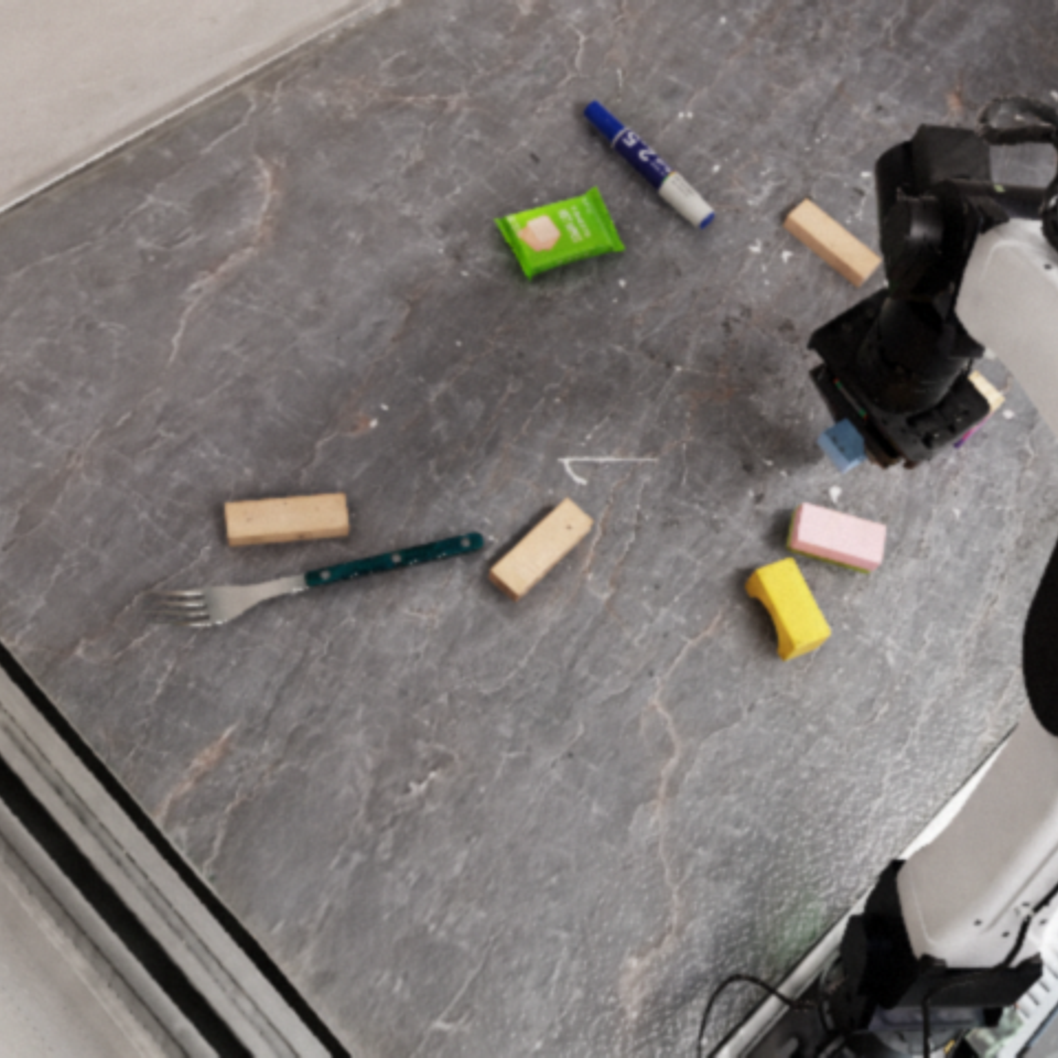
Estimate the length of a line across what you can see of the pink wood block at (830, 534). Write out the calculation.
Actual size ~ 6.3 cm
Edge pixels: (793, 524), (883, 549)
Size in the image = sqrt((883 - 793)**2 + (549 - 524)**2) = 93 px
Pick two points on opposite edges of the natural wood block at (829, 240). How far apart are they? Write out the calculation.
Actual size ~ 7.6 cm
Edge pixels: (793, 211), (870, 274)
Size in the image = sqrt((870 - 793)**2 + (274 - 211)**2) = 99 px
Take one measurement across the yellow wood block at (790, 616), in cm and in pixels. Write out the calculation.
Actual size ~ 6.2 cm
Edge pixels: (766, 566), (808, 651)
Size in the image = sqrt((808 - 766)**2 + (651 - 566)**2) = 95 px
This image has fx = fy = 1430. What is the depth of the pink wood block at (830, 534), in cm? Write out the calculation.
Distance = focal length * actual size / size in the image = 1430 * 6.3 / 93 = 96.9 cm
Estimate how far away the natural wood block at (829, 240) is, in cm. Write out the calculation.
Distance = focal length * actual size / size in the image = 1430 * 7.6 / 99 = 109.8 cm
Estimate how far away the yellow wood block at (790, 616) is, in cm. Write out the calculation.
Distance = focal length * actual size / size in the image = 1430 * 6.2 / 95 = 93.3 cm
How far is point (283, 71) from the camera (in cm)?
106.4
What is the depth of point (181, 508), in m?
0.910
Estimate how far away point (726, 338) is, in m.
1.046
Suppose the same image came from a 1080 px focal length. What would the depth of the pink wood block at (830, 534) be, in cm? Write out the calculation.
Distance = focal length * actual size / size in the image = 1080 * 6.3 / 93 = 73.2 cm
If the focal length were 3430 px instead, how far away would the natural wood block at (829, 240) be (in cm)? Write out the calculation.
Distance = focal length * actual size / size in the image = 3430 * 7.6 / 99 = 263.3 cm
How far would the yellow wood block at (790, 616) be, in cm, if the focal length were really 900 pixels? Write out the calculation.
Distance = focal length * actual size / size in the image = 900 * 6.2 / 95 = 58.7 cm
